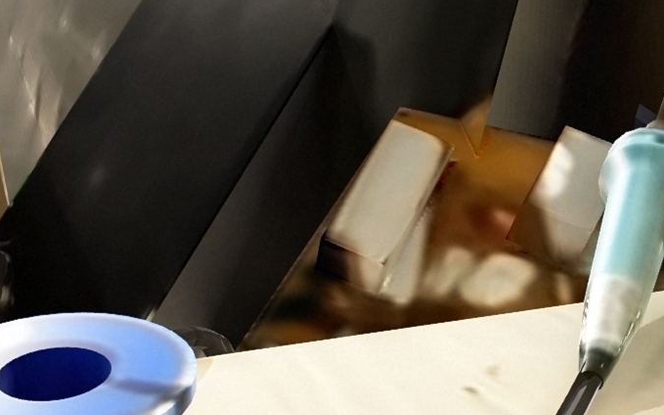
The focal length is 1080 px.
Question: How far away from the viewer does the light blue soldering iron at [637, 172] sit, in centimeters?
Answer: 34.0

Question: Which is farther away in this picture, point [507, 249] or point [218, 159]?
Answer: point [218, 159]

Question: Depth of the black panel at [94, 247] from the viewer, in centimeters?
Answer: 56.0

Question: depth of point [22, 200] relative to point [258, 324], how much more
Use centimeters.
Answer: 27.0

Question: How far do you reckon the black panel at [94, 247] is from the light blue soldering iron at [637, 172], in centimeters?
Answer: 31.1

